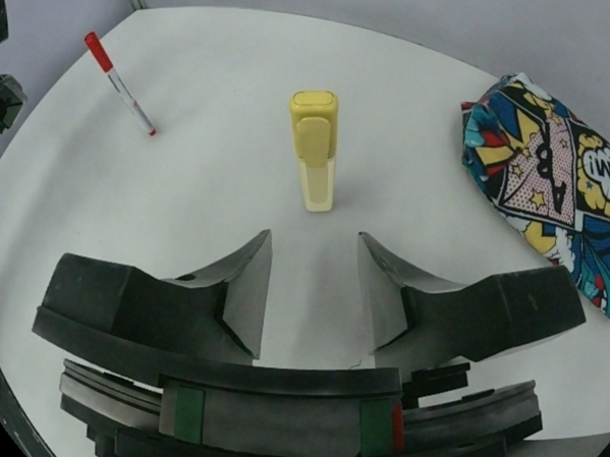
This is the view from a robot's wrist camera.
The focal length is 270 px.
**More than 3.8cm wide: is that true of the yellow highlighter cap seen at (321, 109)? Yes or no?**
No.

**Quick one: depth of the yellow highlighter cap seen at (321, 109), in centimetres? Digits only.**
11.7

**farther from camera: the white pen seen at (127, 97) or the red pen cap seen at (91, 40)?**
white pen

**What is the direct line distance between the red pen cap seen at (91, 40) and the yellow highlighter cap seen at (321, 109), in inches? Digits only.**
8.4

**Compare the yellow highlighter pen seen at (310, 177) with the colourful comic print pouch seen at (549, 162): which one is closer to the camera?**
yellow highlighter pen

